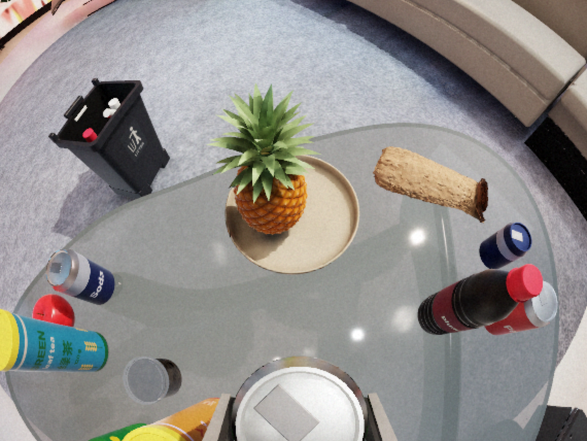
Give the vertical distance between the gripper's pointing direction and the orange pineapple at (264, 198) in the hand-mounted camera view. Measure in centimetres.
Up 8.2 cm
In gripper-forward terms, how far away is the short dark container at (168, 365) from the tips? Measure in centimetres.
Approx. 20.1 cm
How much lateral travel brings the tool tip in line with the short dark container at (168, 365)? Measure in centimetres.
Left 17.0 cm
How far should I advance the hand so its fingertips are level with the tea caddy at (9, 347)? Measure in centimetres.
Approx. 5.9 cm
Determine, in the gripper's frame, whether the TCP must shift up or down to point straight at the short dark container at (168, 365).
Down
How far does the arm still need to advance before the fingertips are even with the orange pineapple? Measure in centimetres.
Approx. 23.6 cm
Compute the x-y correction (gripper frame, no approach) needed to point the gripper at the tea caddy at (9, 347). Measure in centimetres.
Left 29.1 cm, then down 3.5 cm
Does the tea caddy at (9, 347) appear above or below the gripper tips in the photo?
Above
